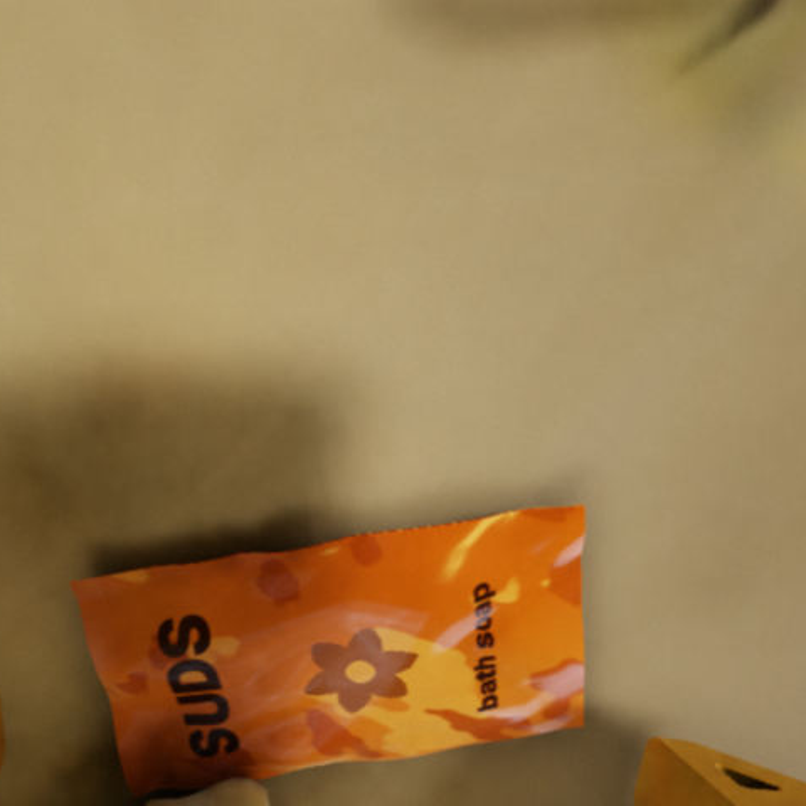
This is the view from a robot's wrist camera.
The side-to-side move that centers the gripper on the small orange packet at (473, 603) is 0.9 in to the right.
To bring the tool in line with the point at (460, 715), nudge it right.
The approach-axis offset between the TCP and the small orange packet is 0.4 in.
To land the fingertips on the point at (337, 603), translate the gripper 0.1 in to the right, 0.5 in up and 0.5 in forward.
Laterally, the point at (394, 539) lies away from the gripper tips by 0.4 in to the right.
To aim directly at the small orange packet, the end effector must shift, in its own camera frame, up.
In the wrist camera image, pointing straight at the point at (394, 539) requires the gripper to move up.
